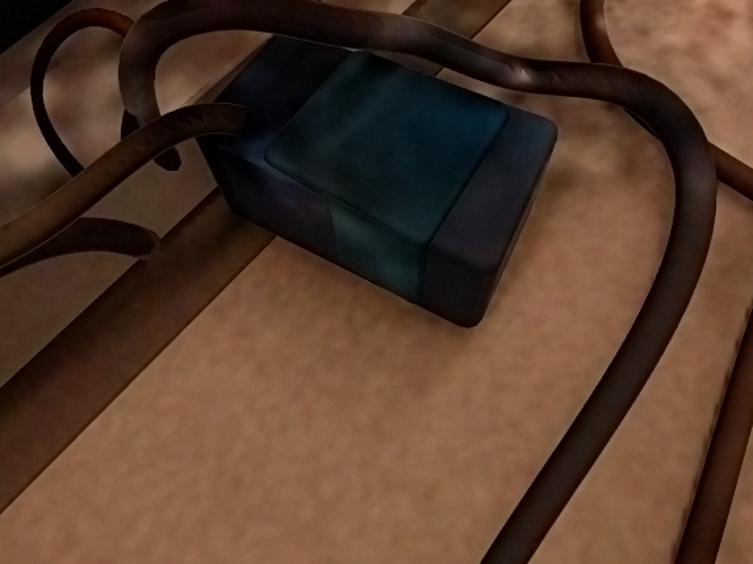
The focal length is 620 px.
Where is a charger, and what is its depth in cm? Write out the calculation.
Location: (326, 134)
Edge pixels: (219, 94), (521, 230)
Size in pixels = √((521 - 219)² + (230 - 94)²) = 331 px
Physical size ≈ 14.8 cm
Distance from the camera = focal length × physical size / size in pixels = 620 × 14.8 / 331 = 27.7 cm
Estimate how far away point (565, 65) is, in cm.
33.0
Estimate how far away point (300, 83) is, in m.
0.284
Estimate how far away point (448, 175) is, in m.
0.252
